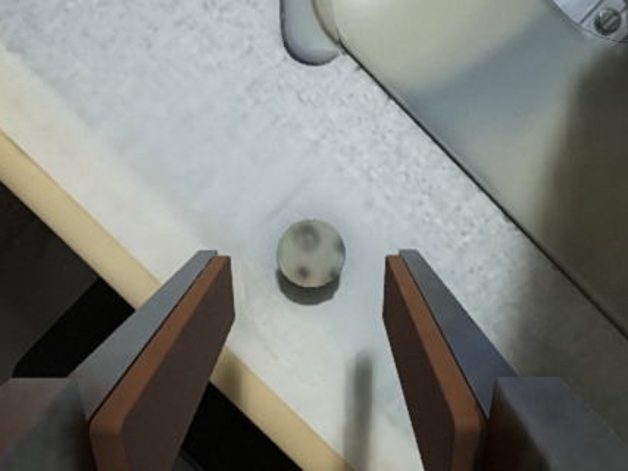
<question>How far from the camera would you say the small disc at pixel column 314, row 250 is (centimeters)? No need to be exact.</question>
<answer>That's 11 centimeters.</answer>
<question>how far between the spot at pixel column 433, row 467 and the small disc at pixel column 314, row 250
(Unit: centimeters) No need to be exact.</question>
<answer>About 7 centimeters.</answer>
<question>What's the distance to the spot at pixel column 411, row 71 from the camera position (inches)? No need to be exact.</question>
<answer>That's 5 inches.</answer>
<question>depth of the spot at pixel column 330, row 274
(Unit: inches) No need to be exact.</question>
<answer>4 inches, roughly.</answer>
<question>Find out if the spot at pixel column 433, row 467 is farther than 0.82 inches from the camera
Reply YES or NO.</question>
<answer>YES</answer>
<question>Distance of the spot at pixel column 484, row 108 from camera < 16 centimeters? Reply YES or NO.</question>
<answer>YES</answer>
